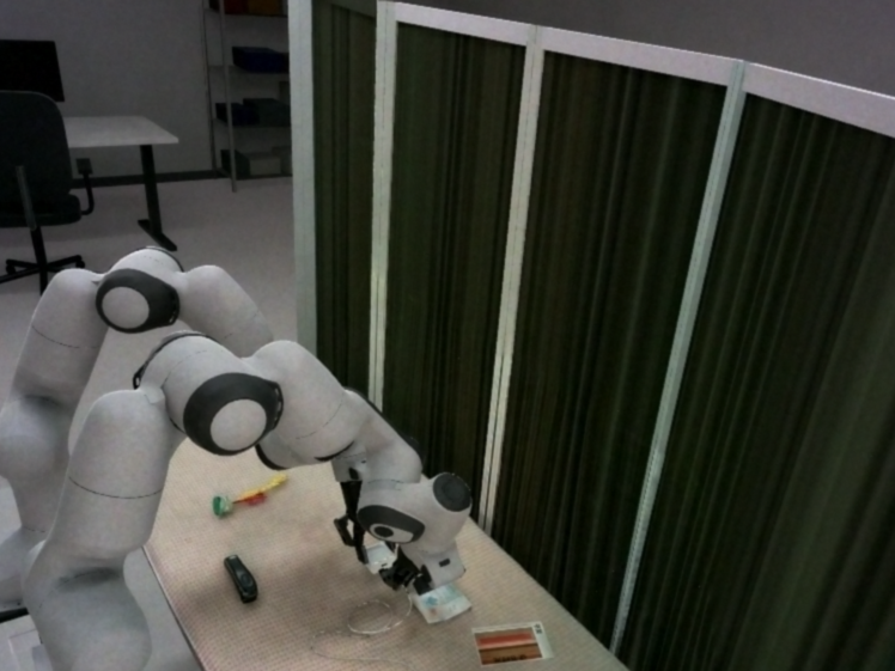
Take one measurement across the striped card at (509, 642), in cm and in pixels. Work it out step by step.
Real span ≈ 13.9 cm
Opposite edges: (476, 647), (547, 638)
Span in pixels = √((547 - 476)² + (647 - 638)²) = 72 px
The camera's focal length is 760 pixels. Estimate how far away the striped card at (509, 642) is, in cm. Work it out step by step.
Distance = focal length × real span / span in pixels = 760 × 13.9 / 72 = 146.7 cm
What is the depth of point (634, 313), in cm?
135.6
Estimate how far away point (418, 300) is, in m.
1.894
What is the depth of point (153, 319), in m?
1.200
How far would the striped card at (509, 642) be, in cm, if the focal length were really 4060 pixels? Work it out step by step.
Distance = focal length × real span / span in pixels = 4060 × 13.9 / 72 = 783.8 cm
